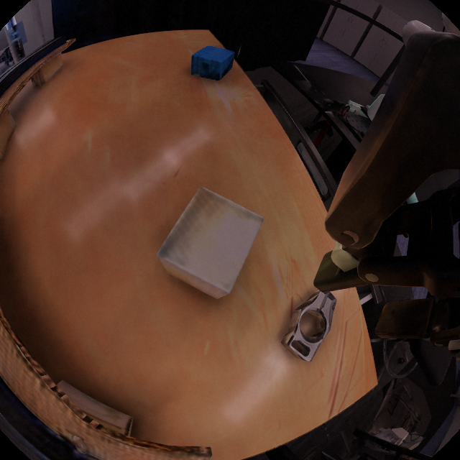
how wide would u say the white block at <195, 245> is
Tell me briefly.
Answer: roughly 1.5 in
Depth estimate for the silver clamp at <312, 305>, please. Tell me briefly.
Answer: I'd estimate 5.4 in.
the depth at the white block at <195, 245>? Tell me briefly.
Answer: 3.9 in, roughly.
